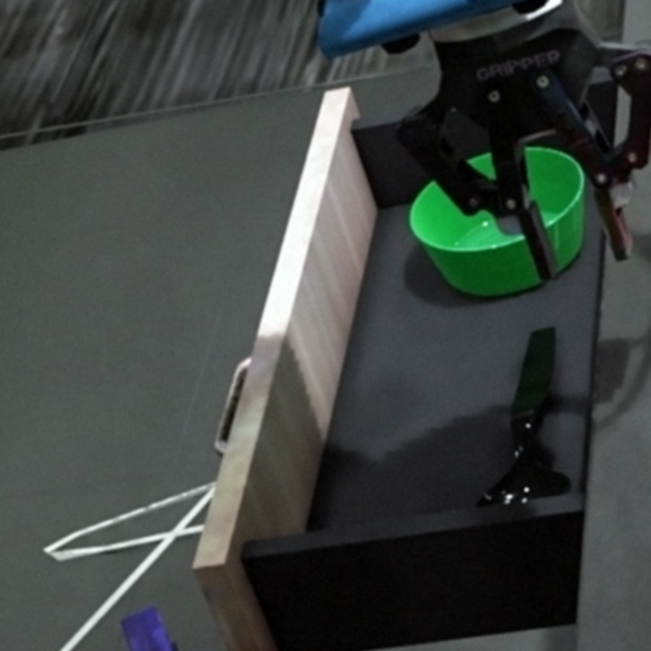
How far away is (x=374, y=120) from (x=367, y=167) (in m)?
0.036

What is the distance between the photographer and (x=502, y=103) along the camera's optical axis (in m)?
1.154

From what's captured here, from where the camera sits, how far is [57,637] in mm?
2728

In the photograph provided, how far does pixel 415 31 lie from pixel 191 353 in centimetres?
207.9

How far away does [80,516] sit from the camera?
9.537 feet

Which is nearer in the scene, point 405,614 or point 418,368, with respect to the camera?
point 405,614

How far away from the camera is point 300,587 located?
132.5 cm

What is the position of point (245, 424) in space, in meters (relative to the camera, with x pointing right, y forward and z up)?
(-0.047, 1.395, -0.057)

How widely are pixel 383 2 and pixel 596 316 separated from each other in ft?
1.650

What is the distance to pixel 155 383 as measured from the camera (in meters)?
3.098

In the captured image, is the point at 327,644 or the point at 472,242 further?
the point at 472,242

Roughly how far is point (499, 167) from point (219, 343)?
1.976 meters

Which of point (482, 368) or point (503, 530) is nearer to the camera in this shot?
point (503, 530)

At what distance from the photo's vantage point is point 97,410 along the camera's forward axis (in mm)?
3088

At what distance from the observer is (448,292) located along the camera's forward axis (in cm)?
160.0

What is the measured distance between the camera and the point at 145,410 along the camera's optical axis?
10.018ft

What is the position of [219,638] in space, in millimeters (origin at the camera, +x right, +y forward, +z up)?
(-116, 2639, -344)
